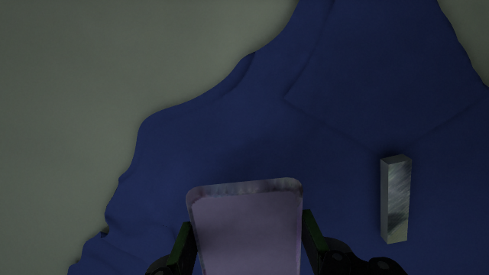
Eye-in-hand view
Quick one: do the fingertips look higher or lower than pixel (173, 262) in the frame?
higher
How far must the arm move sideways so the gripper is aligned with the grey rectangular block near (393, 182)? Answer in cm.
right: 14.9 cm
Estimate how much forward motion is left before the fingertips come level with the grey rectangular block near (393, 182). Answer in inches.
about 1.9 in
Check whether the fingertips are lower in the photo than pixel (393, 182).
yes
